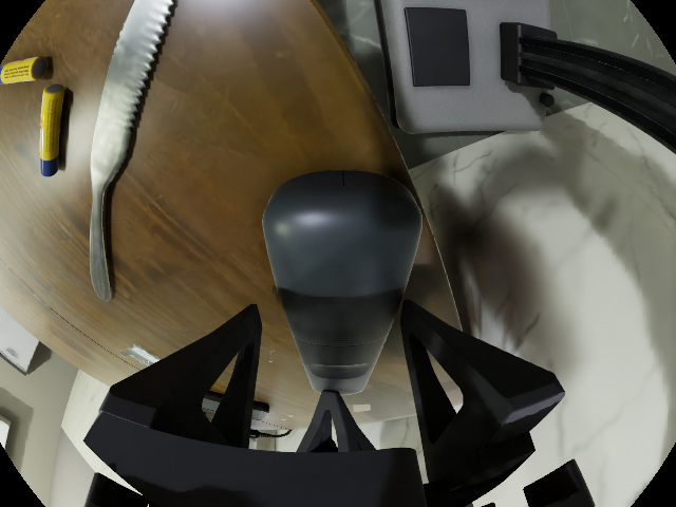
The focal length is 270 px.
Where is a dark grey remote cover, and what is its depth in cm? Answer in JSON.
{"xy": [323, 295], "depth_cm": 9.2}
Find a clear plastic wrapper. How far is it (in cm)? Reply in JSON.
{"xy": [146, 358], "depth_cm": 21.7}
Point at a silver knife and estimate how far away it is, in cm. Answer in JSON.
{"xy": [135, 68], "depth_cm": 5.3}
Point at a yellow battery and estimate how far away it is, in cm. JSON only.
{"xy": [50, 166], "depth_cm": 6.4}
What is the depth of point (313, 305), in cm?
9.8
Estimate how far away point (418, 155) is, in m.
0.850
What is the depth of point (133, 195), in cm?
8.9
